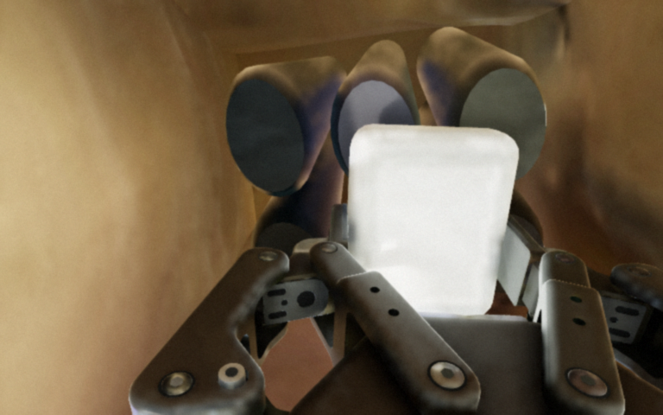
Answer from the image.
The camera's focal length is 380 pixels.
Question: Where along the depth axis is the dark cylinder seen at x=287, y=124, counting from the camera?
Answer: 17 cm

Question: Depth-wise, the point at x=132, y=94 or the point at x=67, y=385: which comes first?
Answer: the point at x=67, y=385

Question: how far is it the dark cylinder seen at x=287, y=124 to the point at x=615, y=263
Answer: 21 cm

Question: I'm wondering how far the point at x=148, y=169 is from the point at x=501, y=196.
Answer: 13 cm

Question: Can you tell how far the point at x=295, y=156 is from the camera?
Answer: 18 cm

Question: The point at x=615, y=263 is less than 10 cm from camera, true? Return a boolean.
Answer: false

